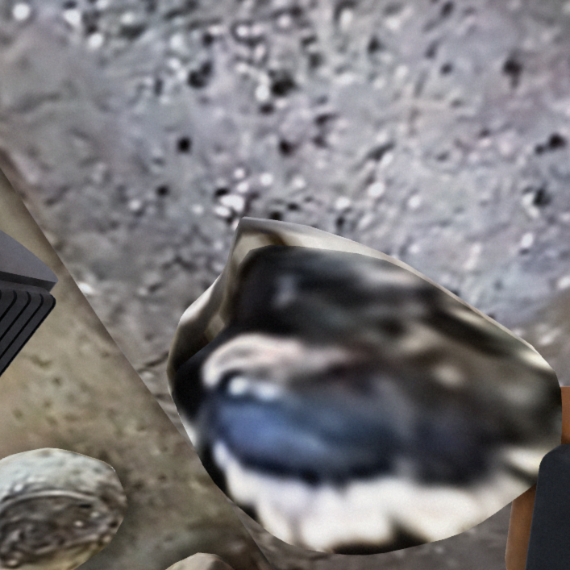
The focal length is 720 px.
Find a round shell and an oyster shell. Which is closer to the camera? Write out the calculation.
Round shell: at (22, 494), depth ≈ 18.8 cm
Oyster shell: at (287, 358), depth ≈ 8.8 cm
Compare the depths: 8.8 < 18.8
Answer: oyster shell
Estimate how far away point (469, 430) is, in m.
0.087
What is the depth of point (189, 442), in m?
0.181
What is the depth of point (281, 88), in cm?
13.2
